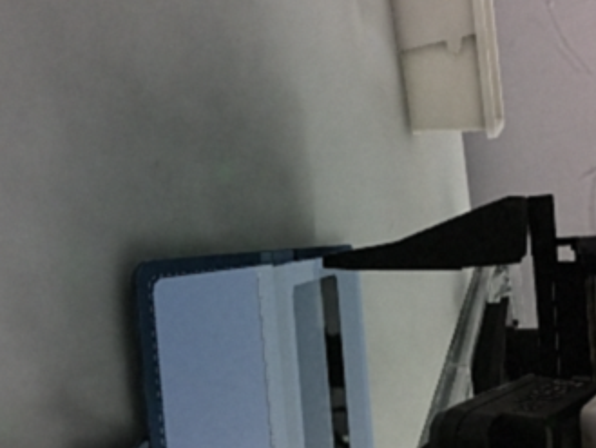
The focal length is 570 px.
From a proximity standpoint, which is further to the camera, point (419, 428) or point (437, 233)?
point (419, 428)

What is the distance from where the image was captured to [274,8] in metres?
0.232

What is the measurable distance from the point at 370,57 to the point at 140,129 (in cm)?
23.6

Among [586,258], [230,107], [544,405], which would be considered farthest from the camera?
[230,107]

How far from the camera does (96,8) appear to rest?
139 millimetres

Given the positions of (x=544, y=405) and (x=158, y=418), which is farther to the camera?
(x=158, y=418)

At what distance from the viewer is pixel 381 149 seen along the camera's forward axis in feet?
1.177

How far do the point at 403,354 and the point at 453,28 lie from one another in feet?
0.734

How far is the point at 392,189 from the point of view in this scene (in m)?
0.374

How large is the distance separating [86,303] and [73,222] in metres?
0.018

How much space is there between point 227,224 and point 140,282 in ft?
0.167

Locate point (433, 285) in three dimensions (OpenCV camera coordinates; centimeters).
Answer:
(11.3, 5.1, 47.0)

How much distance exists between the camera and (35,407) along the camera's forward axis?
11.0 centimetres

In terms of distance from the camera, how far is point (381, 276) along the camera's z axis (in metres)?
0.334

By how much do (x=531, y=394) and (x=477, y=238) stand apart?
0.065 meters

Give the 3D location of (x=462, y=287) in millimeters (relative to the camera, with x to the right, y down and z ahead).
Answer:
(177, 69, 611)

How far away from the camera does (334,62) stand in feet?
0.958

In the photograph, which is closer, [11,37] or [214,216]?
[11,37]

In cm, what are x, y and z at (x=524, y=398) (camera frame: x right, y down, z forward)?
(4.8, 3.7, 11.8)

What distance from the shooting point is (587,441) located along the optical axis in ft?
0.356

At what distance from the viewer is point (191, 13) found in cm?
17.6

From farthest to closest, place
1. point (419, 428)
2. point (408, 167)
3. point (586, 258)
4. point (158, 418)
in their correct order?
1. point (408, 167)
2. point (419, 428)
3. point (586, 258)
4. point (158, 418)

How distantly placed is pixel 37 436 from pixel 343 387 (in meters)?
0.135
